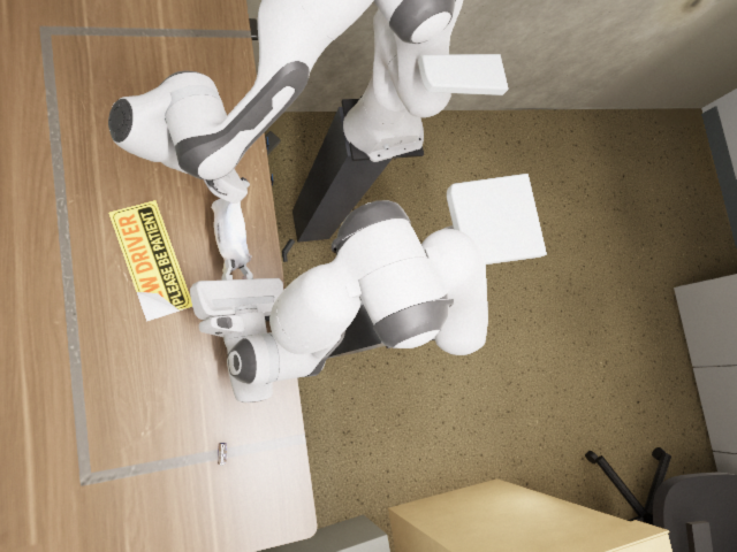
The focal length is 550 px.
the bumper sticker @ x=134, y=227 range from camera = 1.27 m
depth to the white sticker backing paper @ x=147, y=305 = 1.24 m
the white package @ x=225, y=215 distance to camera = 1.15 m
